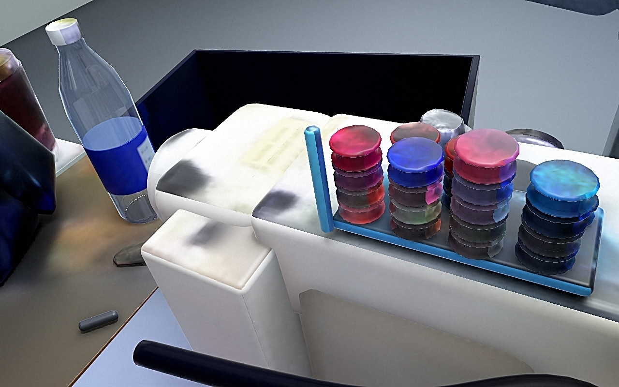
Input: What is the true 3D distance from the clear water bottle at (86, 104) to the bobbin at (553, 178)? Tell me briefly.
Output: 44 centimeters or so.
Input: What's the distance to the bobbin at (553, 178) from the camera position? Tell me briefly.
Output: Maybe 15 centimeters.
Input: By how much does the camera's distance to the clear water bottle at (86, 104) exceed its distance to the point at (368, 227)? Tell me briefly.
Output: Close to 28 centimeters.
Input: Distance of the point at (138, 137) from the lens? Tell me briefly.
Output: Depth: 52 centimeters.
Input: The point at (438, 214) is it farther from camera than the point at (353, 113)? Reply YES or NO.
Output: NO
